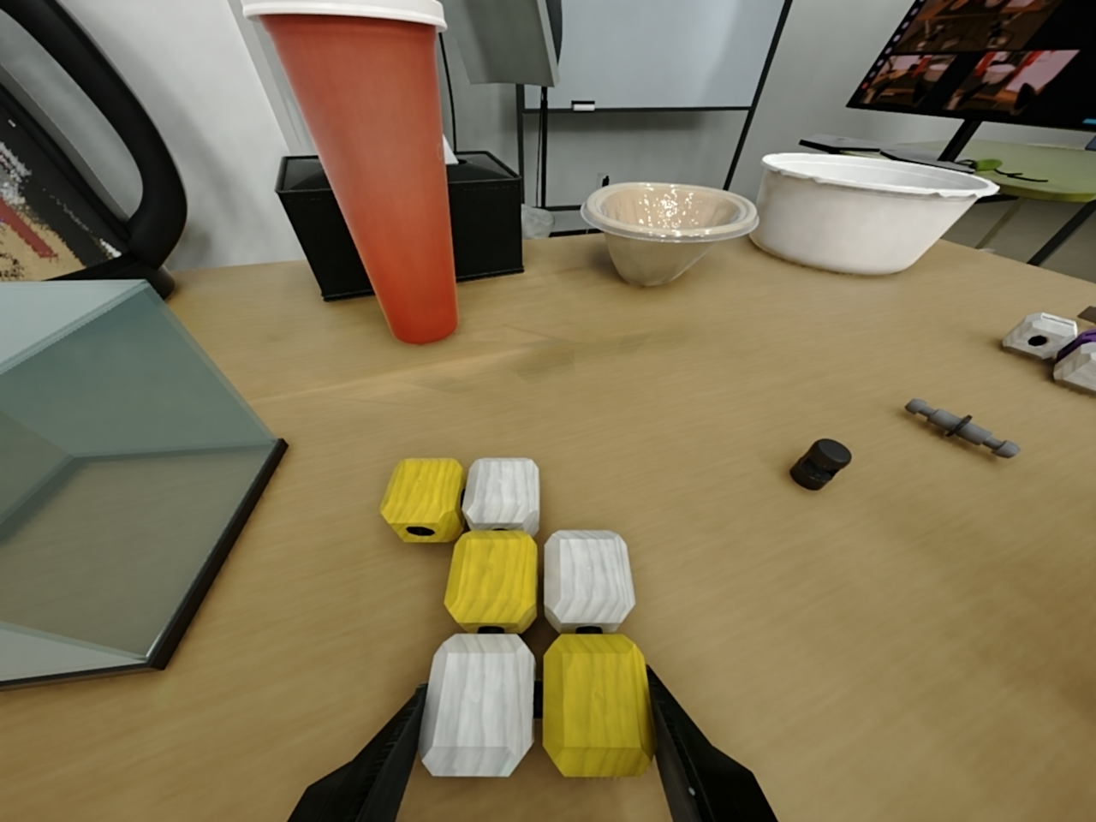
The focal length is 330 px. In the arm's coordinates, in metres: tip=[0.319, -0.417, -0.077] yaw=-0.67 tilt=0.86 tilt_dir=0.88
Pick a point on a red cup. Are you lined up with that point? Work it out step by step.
Red cup: pixel (390, 151)
Going straight down, the gripper lands at: (537, 679)
Offset right in the picture ≈ -0.085 m
Offset up in the picture ≈ 0.207 m
Picture right, in the arm's axes = (cos(yaw), sin(yaw)) = (cos(-0.67), sin(-0.67)) = (0.784, -0.621)
Picture up, in the arm's axes = (-sin(yaw), cos(yaw)) = (0.621, 0.784)
Move = offset right * picture right + offset up * picture up = -0.085 * (0.784, -0.621) + 0.207 * (0.621, 0.784) = (0.062, 0.215) m
Target = tip + move = (0.319, -0.417) + (0.062, 0.215) = (0.381, -0.202) m
Distance to move = sqrt(0.062^2 + 0.215^2) = 0.224 m
Lined up (within 0.02 m)? 0.224 >= 0.02, so no
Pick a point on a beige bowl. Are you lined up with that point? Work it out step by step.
Beige bowl: pixel (677, 237)
Going straight down, the gripper lands at: (537, 679)
Offset right in the picture ≈ 0.111 m
Offset up in the picture ≈ 0.288 m
Picture right, in the arm's axes = (cos(yaw), sin(yaw)) = (cos(-0.67), sin(-0.67)) = (0.784, -0.621)
Picture up, in the arm's axes = (-sin(yaw), cos(yaw)) = (0.621, 0.784)
Move = offset right * picture right + offset up * picture up = 0.111 * (0.784, -0.621) + 0.288 * (0.621, 0.784) = (0.266, 0.157) m
Target = tip + move = (0.319, -0.417) + (0.266, 0.157) = (0.585, -0.260) m
Distance to move = sqrt(0.266^2 + 0.157^2) = 0.309 m
Lined up (within 0.02 m)? 0.309 >= 0.02, so no
